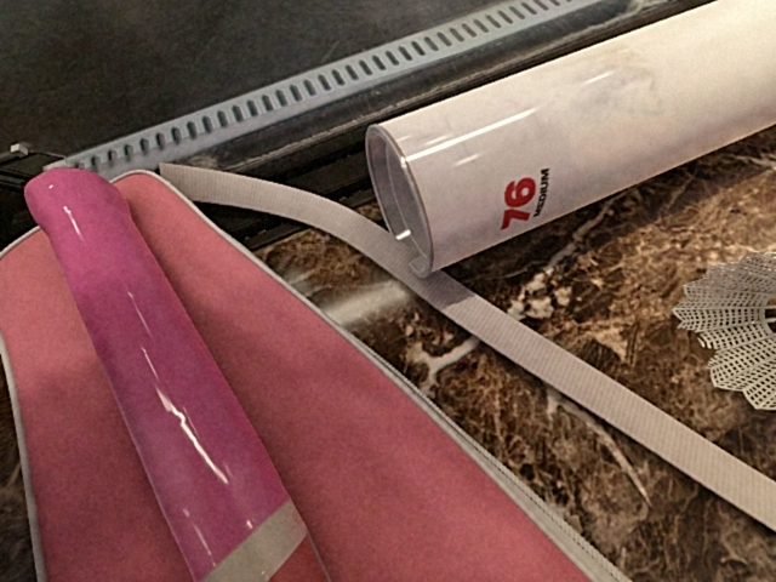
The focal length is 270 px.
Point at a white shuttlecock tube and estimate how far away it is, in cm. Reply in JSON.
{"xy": [616, 98], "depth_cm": 9.5}
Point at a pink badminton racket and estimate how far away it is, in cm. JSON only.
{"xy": [190, 416], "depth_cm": 7.4}
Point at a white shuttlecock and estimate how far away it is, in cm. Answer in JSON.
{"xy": [757, 364], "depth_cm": 11.8}
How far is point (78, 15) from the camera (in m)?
0.25
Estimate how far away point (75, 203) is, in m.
0.10
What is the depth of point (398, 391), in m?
0.10
